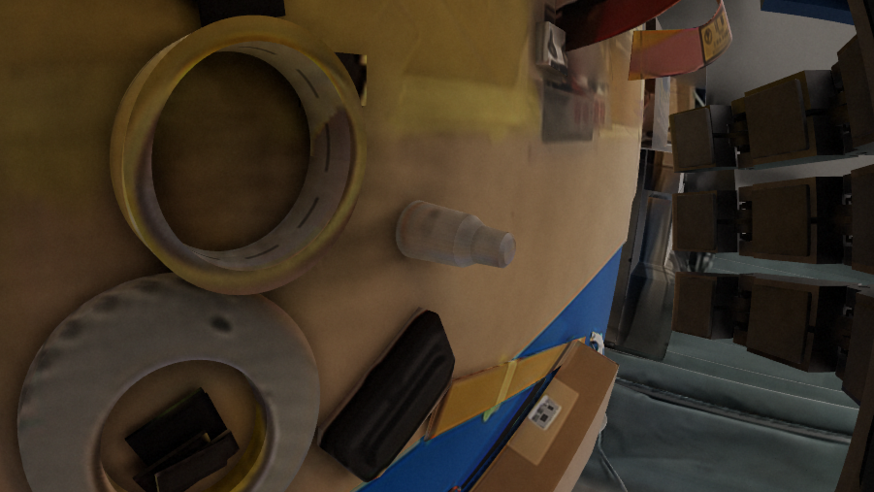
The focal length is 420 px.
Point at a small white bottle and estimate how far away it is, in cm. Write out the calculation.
Position in the image: (418, 230)
Opposite edges: (431, 261), (445, 207)
Span in pixels = √((445 − 431)² + (261 − 207)²) = 56 px
Real span ≈ 2.9 cm
Depth = focal length × real span ÷ span in pixels = 420 × 2.9 ÷ 56 = 21.8 cm
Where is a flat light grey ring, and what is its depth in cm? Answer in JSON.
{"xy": [144, 337], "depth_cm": 11.8}
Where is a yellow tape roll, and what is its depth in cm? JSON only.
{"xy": [315, 89], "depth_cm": 15.0}
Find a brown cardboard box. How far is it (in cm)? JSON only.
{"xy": [542, 475], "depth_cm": 43.5}
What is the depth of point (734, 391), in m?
0.736
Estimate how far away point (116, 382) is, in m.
0.110
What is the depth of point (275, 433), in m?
0.168
